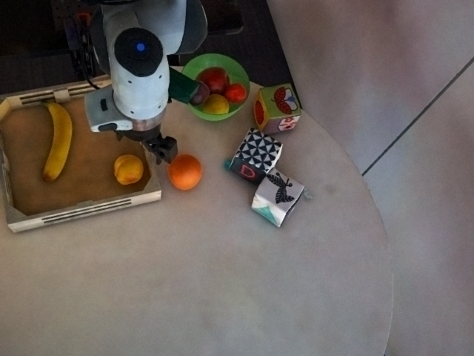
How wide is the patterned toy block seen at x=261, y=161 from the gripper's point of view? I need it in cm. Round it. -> My estimate is 8 cm.
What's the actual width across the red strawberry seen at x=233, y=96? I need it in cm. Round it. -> Something like 5 cm.
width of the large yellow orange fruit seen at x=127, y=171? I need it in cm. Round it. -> Just about 6 cm.
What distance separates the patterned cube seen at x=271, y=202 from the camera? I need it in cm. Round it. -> The camera is 112 cm from the patterned cube seen at x=271, y=202.
